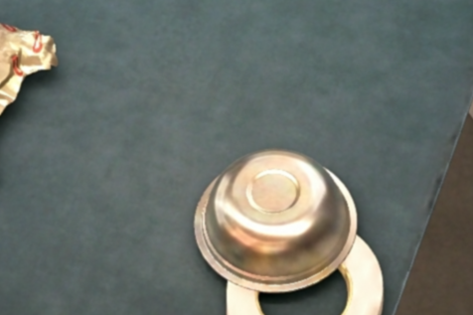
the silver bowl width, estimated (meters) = 0.12
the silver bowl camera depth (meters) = 1.25
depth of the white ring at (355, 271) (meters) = 1.28
